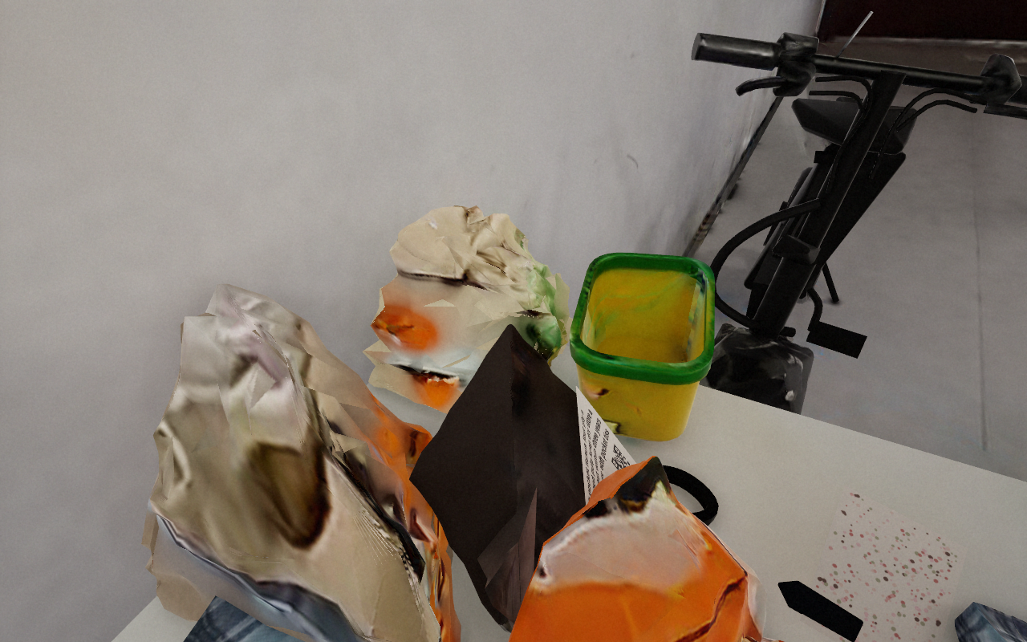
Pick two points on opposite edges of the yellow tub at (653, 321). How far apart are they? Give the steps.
Real size ≈ 15.0 cm
Edge pixels: (635, 438), (647, 253)
Size in the image = √((647 − 635)² + (438 − 253)²) = 185 px
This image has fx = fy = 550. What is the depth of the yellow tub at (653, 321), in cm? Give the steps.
Depth = focal length × real size / size in the image = 550 × 15.0 / 185 = 44.6 cm
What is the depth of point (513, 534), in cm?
27.6
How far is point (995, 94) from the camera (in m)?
0.69
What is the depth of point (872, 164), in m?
1.11
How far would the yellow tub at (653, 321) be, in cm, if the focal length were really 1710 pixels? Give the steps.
Depth = focal length × real size / size in the image = 1710 × 15.0 / 185 = 138.6 cm
